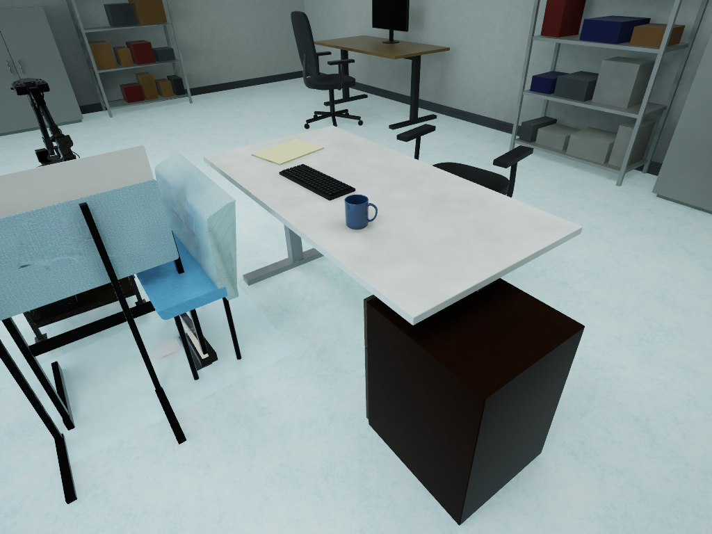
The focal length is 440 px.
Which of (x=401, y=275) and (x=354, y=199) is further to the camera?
(x=354, y=199)

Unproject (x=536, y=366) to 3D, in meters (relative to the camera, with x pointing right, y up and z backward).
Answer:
(0.470, -0.260, -1.157)

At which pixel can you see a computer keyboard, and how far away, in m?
(298, 175), 1.849 m

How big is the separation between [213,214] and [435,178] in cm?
89.5

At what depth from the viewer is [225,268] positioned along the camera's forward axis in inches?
64.17

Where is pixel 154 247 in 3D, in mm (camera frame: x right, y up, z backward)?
(-717, 70, -1577)

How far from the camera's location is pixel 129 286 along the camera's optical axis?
2.203 meters

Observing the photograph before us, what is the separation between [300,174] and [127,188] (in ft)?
2.197

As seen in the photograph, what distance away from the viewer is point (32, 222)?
4.330ft

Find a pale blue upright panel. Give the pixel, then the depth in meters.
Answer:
(201, 200), 1.606 meters

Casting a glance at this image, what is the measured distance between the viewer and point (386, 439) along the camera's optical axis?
1.611m

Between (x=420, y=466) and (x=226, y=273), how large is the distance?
950mm

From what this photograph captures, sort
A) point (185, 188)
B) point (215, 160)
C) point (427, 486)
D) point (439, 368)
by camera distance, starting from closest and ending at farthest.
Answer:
point (439, 368) < point (427, 486) < point (185, 188) < point (215, 160)

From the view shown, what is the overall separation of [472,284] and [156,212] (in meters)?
1.078

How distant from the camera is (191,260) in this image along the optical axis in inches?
70.71

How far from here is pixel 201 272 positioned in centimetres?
171.9

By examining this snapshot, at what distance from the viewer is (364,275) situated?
4.170 ft

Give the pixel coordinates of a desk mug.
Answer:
(354, 208)

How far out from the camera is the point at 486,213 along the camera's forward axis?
1568mm

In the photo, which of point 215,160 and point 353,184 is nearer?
point 353,184
